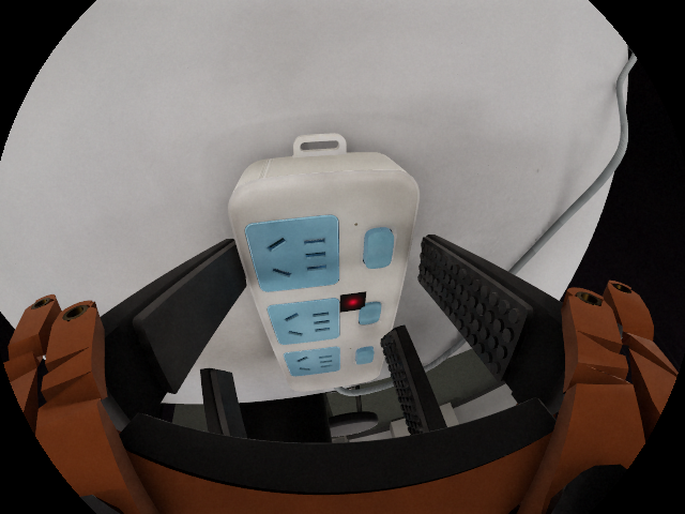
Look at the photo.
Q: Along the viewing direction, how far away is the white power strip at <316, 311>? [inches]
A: 4.4 inches or so.
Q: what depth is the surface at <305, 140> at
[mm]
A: Roughly 88 millimeters from the viewpoint.
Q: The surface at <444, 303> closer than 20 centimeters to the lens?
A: yes
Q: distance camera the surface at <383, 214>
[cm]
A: Somewhere near 8.8 centimeters.
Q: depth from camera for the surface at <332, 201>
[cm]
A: About 8.1 centimeters from the camera.
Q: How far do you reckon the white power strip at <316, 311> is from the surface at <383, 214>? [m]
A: 0.055 meters or so.
